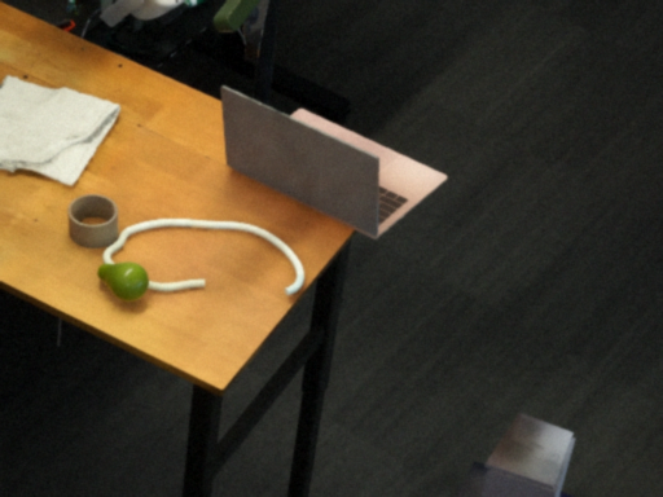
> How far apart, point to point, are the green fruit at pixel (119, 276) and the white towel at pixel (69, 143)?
It comes to 0.38 m.
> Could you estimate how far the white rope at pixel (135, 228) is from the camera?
3.76 m from the camera.
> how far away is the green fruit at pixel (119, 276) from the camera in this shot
3.61 m or so.
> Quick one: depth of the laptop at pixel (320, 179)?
I'd estimate 3.76 m.
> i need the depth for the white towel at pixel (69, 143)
Approximately 3.89 m.
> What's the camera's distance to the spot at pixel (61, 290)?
3.65 m or so.
